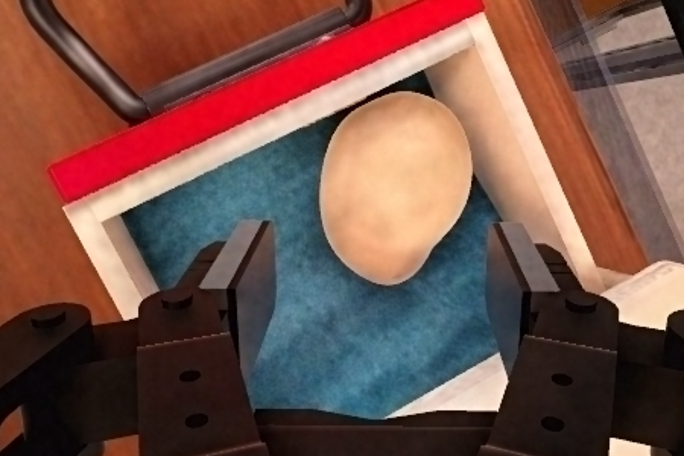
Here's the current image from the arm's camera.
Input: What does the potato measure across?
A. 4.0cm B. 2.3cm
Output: A. 4.0cm
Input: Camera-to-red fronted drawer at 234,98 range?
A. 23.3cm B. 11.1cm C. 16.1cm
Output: C. 16.1cm
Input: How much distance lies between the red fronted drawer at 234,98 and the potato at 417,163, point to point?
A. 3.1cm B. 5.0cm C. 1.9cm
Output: B. 5.0cm
